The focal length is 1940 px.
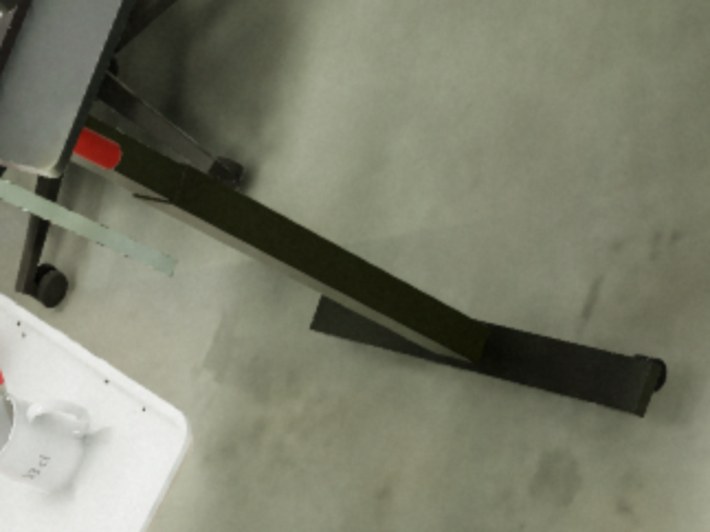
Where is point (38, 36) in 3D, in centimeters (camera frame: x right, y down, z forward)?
(-29.9, -21.8, 185.6)

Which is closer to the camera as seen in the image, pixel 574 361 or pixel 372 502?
pixel 574 361

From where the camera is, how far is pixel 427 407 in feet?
8.88

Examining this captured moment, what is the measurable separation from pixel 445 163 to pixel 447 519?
550 mm

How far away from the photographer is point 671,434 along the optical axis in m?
2.42

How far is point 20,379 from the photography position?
210.7 cm

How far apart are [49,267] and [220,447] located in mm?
564

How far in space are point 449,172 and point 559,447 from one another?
1.659ft

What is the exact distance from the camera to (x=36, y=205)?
199.0cm

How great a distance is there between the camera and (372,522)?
269.9 cm

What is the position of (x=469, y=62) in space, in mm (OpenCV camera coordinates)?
(171, -305, 2901)

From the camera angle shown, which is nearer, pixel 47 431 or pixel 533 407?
pixel 47 431

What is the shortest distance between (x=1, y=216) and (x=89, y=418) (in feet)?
5.43

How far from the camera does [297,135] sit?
10.163 feet

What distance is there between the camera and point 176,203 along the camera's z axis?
7.181 feet

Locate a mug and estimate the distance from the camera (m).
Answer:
[40, 438], 1.950 m

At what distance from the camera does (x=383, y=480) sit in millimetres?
2713
